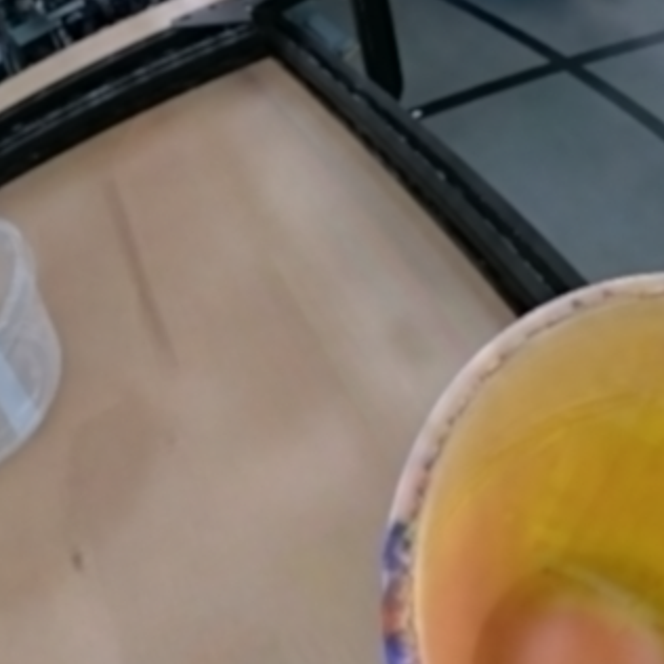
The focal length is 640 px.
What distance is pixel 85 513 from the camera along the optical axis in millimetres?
198

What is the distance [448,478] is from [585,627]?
9.1 cm

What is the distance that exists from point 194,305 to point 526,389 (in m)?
0.17

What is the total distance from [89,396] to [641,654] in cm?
20.5

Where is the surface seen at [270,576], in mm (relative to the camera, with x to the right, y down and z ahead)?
(-17, 70, 174)

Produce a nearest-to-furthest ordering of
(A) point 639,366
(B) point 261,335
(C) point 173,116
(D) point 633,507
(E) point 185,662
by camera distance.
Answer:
(A) point 639,366, (D) point 633,507, (E) point 185,662, (B) point 261,335, (C) point 173,116

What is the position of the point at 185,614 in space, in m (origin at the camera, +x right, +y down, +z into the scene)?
(-0.042, 0.082, 0.170)

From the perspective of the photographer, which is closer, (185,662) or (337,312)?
(185,662)

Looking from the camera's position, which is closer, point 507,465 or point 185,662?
point 507,465

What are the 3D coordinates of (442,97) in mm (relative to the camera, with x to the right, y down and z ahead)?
(334, -695, 1800)

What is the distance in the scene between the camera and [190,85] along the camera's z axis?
1.180 ft

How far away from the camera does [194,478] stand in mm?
199

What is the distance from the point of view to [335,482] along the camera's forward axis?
0.622ft

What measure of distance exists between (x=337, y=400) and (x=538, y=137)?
5.269 ft

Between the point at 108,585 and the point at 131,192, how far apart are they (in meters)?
0.20

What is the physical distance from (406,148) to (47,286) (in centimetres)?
17.2

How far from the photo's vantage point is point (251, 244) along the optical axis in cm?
26.3

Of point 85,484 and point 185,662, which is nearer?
point 185,662

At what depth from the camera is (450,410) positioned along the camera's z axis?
80 millimetres

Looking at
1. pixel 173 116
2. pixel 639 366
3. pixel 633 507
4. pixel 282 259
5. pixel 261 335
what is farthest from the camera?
pixel 173 116

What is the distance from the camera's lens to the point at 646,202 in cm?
140.1

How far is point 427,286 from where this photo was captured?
0.758 ft

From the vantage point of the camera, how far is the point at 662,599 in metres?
0.14
